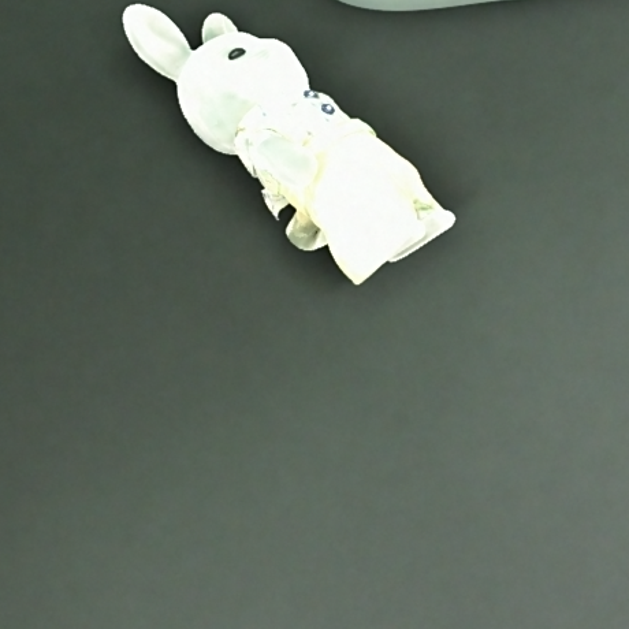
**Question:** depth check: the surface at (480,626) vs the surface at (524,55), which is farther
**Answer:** the surface at (524,55)

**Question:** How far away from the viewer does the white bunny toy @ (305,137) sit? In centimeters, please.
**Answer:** 16.9 cm

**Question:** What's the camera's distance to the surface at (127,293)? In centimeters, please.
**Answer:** 18.9 cm

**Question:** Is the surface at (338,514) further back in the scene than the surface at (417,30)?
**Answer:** no

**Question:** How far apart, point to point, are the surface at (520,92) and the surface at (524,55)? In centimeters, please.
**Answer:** 1.3 cm

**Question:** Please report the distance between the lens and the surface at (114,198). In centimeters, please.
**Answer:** 19.6 cm

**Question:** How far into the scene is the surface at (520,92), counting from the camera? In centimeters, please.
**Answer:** 20.7 cm

